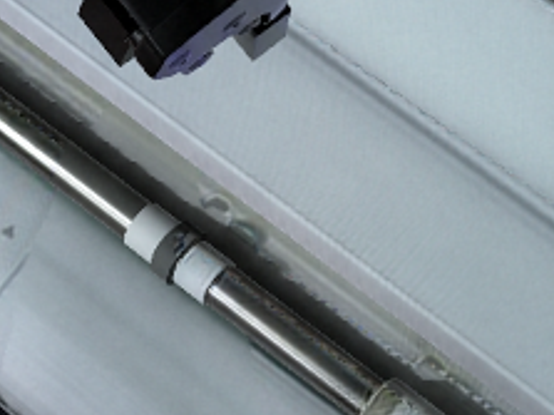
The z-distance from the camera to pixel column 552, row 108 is 419 mm.
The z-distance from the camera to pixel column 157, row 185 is 532 mm.
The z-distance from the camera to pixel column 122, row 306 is 522 mm.
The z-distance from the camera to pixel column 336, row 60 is 435 mm.
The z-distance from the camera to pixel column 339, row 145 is 427 mm.
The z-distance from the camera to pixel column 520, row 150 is 423 mm.
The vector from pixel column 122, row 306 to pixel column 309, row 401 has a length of 54 mm.
